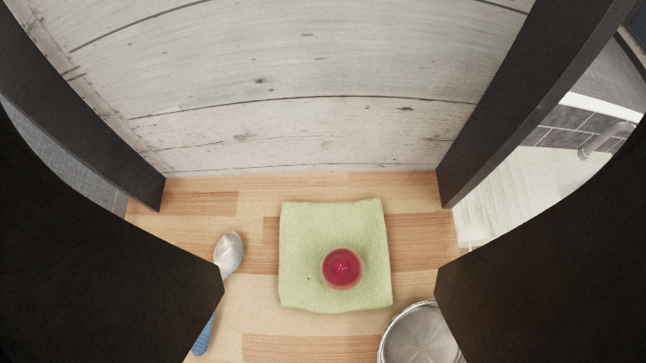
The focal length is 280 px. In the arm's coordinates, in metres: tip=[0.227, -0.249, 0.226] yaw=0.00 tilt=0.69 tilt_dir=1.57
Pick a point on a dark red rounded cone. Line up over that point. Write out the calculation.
Dark red rounded cone: pixel (349, 269)
Going straight down, the gripper lands at: (334, 292)
Error right in the picture ≈ 0.012 m
Error up in the picture ≈ 0.018 m
Picture right, in the arm's axes = (cos(yaw), sin(yaw)) = (cos(0.00), sin(0.00)) = (1.000, 0.000)
Picture up, in the arm's axes = (-sin(yaw), cos(yaw)) = (0.000, 1.000)
Move = error right × picture right + error up × picture up = 0.012 × (1.000, 0.000) + 0.018 × (0.000, 1.000) = (0.012, 0.018) m
Goal = tip + move = (0.227, -0.249) + (0.012, 0.018) = (0.239, -0.231) m
Distance to move = √(0.012² + 0.018²) = 0.022 m
Lined up before the move (within 0.02 m)? 0.022 ≥ 0.02, so no
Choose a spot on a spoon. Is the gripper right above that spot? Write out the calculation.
Spoon: pixel (234, 248)
Going straight down, the gripper lands at: (334, 292)
Error right in the picture ≈ -0.103 m
Error up in the picture ≈ 0.038 m
Picture right, in the arm's axes = (cos(yaw), sin(yaw)) = (cos(0.00), sin(0.00)) = (1.000, 0.000)
Picture up, in the arm's axes = (-sin(yaw), cos(yaw)) = (0.000, 1.000)
Move = error right × picture right + error up × picture up = -0.103 × (1.000, 0.000) + 0.038 × (0.000, 1.000) = (-0.103, 0.038) m
Goal = tip + move = (0.227, -0.249) + (-0.103, 0.038) = (0.124, -0.211) m
Distance to move = √((-0.103)² + 0.038²) = 0.110 m
Lined up (within 0.02 m)? 0.110 ≥ 0.02, so no
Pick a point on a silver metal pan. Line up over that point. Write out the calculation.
Silver metal pan: pixel (422, 344)
Going straight down, the gripper lands at: (334, 292)
Error right in the picture ≈ 0.085 m
Error up in the picture ≈ -0.056 m
Picture right, in the arm's axes = (cos(yaw), sin(yaw)) = (cos(0.00), sin(0.00)) = (1.000, 0.000)
Picture up, in the arm's axes = (-sin(yaw), cos(yaw)) = (0.000, 1.000)
Move = error right × picture right + error up × picture up = 0.085 × (1.000, 0.000) + (-0.056) × (0.000, 1.000) = (0.085, -0.056) m
Goal = tip + move = (0.227, -0.249) + (0.085, -0.056) = (0.312, -0.305) m
Distance to move = √(0.085² + (-0.056)²) = 0.102 m
Lined up before the move (within 0.02 m)? 0.102 ≥ 0.02, so no
